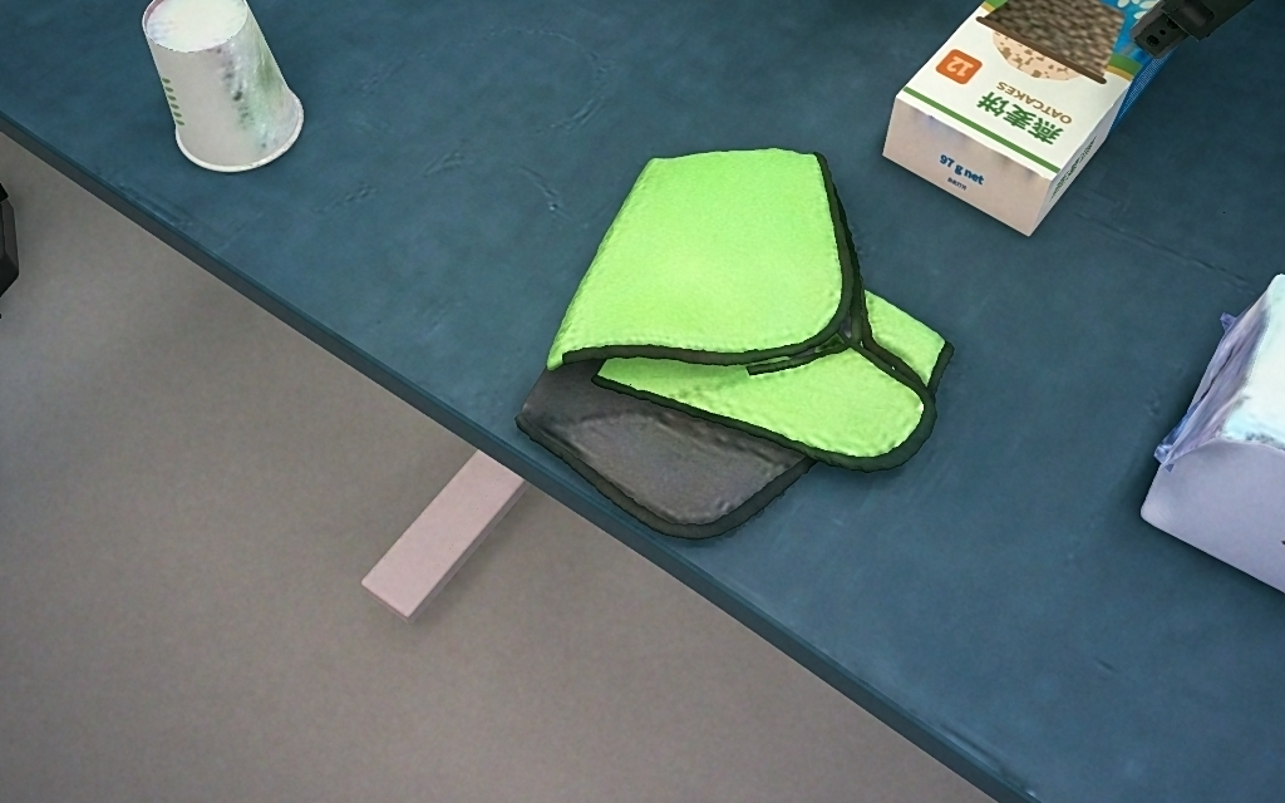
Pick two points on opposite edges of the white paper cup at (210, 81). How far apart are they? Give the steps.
Actual span: about 6.2 cm
Edges: (165, 95), (275, 62)
Apparent span = sqrt((275 - 165)^2 + (95 - 62)^2) = 115 px
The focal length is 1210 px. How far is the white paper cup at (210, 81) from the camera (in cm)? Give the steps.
Distance from the camera = focal length * actual span / apparent span = 1210 * 6.2 / 115 = 65.2 cm
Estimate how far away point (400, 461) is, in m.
1.445
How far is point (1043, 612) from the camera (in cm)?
56.1
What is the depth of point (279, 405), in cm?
148.4
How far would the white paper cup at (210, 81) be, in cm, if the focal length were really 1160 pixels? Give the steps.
Distance from the camera = focal length * actual span / apparent span = 1160 * 6.2 / 115 = 62.5 cm
